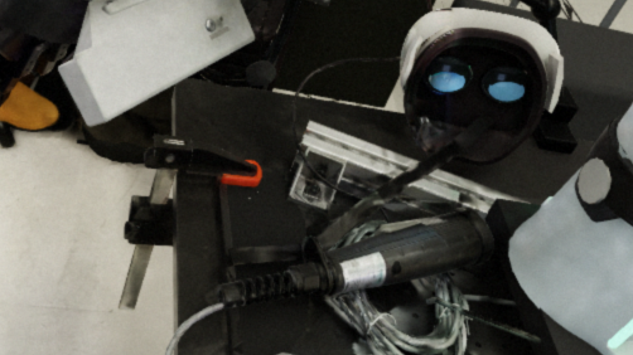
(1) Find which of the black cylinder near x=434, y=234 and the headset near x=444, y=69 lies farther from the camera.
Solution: The headset lies farther out.
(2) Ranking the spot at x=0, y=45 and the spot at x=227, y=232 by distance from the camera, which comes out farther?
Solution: The spot at x=227, y=232.
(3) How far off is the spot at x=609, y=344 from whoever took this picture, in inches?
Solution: About 23.5 inches.
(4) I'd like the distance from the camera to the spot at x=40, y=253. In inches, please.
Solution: Estimated at 56.5 inches.
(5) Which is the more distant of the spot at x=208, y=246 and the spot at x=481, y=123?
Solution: That would be the spot at x=481, y=123.
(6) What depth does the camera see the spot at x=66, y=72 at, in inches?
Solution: 15.3 inches or so.
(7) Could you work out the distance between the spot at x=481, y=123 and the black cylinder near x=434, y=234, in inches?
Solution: Estimated: 8.1 inches.
